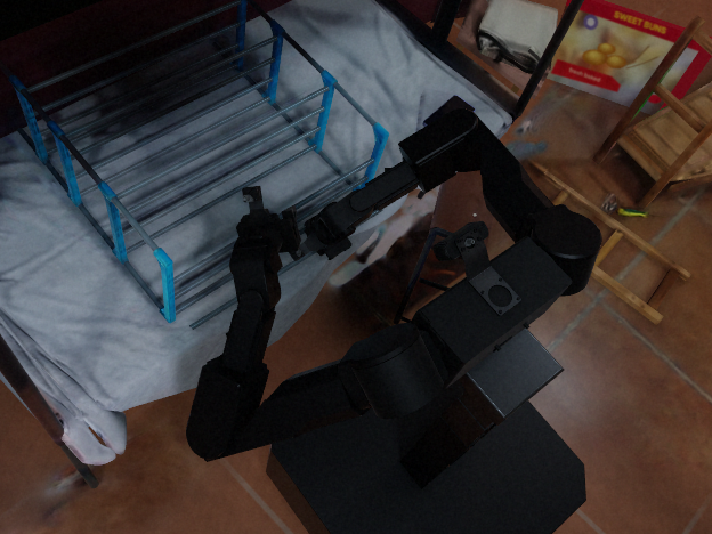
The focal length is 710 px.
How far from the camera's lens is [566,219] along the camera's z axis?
1.27 metres

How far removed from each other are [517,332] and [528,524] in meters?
0.65

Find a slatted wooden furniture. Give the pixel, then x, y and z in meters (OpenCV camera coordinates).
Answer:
(685,131), at (1.187, -0.488, 2.558)

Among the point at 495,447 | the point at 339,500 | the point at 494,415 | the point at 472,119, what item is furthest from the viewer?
the point at 495,447

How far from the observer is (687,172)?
2.48m

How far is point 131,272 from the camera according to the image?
1563mm

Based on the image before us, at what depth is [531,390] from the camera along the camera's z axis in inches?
47.49

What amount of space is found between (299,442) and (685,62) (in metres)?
1.98

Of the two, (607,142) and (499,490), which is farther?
(607,142)

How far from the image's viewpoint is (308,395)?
1145 millimetres

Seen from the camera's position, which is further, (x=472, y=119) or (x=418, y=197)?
(x=418, y=197)

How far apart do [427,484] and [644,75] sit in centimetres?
183.2

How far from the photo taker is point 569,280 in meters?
1.19

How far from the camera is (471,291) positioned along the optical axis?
114.7 centimetres

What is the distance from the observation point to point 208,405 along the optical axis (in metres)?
1.21

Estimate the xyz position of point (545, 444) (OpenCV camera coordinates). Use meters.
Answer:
(0.472, 0.441, 1.763)

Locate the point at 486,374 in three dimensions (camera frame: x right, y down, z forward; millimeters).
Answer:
(222, 184, 1207)

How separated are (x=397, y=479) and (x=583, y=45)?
70.43 inches
